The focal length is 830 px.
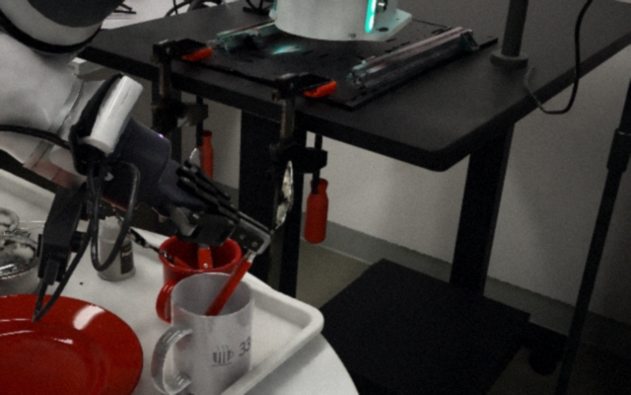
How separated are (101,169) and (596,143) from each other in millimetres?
1634

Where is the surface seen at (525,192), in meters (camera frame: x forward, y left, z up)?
(2.183, -0.553, 0.014)

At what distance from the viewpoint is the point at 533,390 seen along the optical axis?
2.038 m

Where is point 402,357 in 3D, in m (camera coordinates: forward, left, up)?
(1.755, -0.184, -0.338)

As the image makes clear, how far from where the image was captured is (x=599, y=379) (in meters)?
2.095

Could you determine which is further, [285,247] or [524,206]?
[524,206]

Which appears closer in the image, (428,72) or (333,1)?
(333,1)

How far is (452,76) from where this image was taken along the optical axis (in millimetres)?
1166

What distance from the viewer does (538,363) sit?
208.4 cm

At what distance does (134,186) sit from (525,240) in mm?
1766

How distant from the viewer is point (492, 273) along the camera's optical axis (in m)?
2.320

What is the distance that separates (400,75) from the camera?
1.114 m

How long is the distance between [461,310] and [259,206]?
901 millimetres

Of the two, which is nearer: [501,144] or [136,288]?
[136,288]

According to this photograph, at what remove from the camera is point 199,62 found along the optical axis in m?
1.118

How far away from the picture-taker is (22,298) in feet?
2.994

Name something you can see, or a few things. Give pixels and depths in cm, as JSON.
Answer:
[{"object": "steel spoon", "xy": [240, 274], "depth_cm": 79.9}]

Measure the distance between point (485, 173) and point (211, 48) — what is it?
101.0 centimetres
